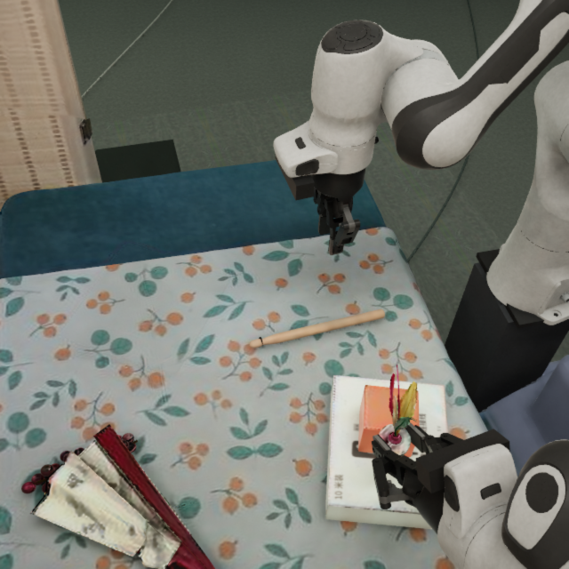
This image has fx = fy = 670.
dist the wooden stick located at (336,323) to the spot at (393,250): 218 mm.
distance from the feather-like ornament located at (399,445) to the spot at (231,378): 332 mm.
lens-to-wooden stick located at (336,323) distance: 1108 mm.
depth order the spot at (511,28) vs the spot at (393,250) - farther: The spot at (393,250).
distance camera to the feather-like ornament located at (399,445): 811 mm.
estimated depth of the spot at (22,218): 1269 mm.
